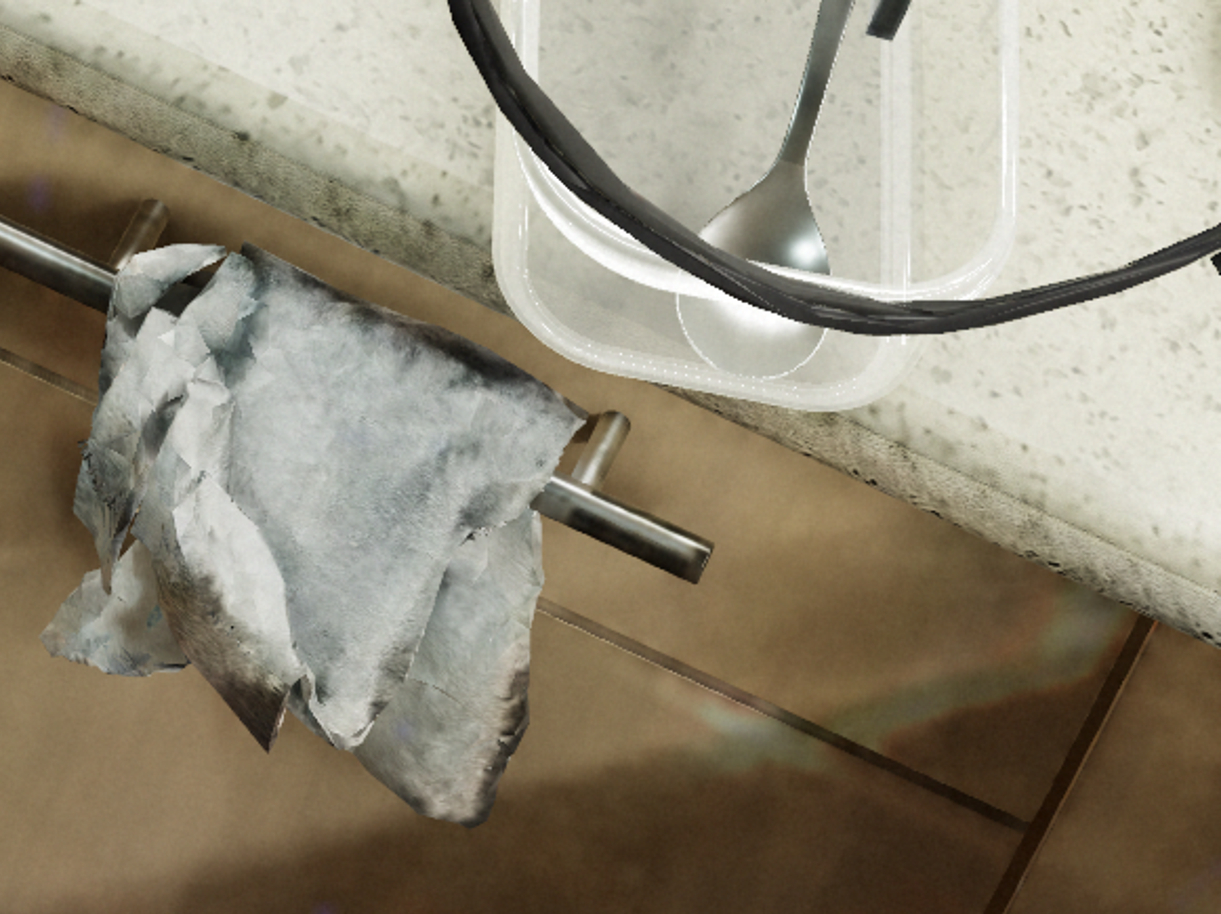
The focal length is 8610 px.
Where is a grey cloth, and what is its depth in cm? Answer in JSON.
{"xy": [375, 486], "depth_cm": 220.9}
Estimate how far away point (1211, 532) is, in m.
2.140
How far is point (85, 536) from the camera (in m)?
2.341
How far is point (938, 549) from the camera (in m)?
2.221
